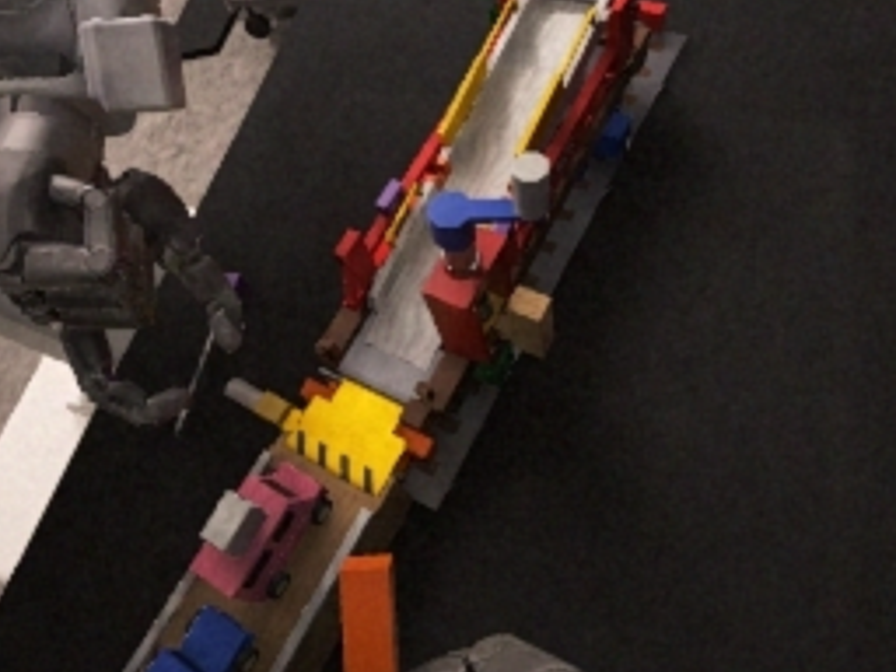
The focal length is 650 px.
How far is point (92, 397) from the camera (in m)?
0.363
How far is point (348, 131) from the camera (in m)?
0.564
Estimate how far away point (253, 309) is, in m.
0.500
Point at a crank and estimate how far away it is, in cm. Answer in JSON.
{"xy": [453, 236], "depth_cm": 28.0}
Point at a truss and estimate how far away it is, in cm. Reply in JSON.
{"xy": [358, 264], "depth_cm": 38.4}
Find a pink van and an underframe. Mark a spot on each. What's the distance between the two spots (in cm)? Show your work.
Pink van: pixel (299, 502), depth ~ 33.2 cm
Underframe: pixel (442, 397), depth ~ 36.6 cm
Difference across the image ~ 8.9 cm
Depth difference = 36.6 - 33.2 = 3.4 cm
Distance = sqrt(difference across the image**2 + depth difference**2) = sqrt(8.9**2 + 3.4**2) = 9.5 cm
